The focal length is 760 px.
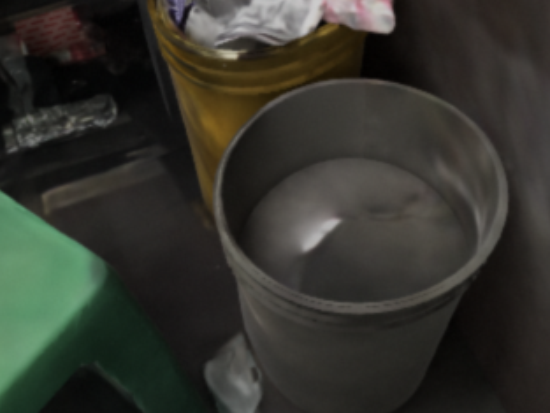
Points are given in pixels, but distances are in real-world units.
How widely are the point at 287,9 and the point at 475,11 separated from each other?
0.194 metres

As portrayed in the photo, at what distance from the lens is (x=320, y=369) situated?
2.698 feet

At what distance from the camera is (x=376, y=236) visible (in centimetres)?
86.6

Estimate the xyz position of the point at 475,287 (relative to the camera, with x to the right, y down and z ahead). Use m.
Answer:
(0.246, 0.098, 0.953)

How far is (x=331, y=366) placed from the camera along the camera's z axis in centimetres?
80.8

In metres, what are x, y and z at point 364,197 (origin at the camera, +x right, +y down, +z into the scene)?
(0.105, -0.011, 0.896)

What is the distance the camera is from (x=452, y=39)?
80.4 cm

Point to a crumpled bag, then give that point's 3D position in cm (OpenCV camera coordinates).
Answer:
[296,14], at (2.2, -20.5, 79.8)

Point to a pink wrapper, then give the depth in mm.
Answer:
[373, 6], 792 mm

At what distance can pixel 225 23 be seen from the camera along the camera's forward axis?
2.675 ft

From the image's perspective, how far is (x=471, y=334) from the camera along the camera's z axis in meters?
1.020

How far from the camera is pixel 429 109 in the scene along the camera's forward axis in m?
0.819

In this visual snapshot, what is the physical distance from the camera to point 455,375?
40.46 inches
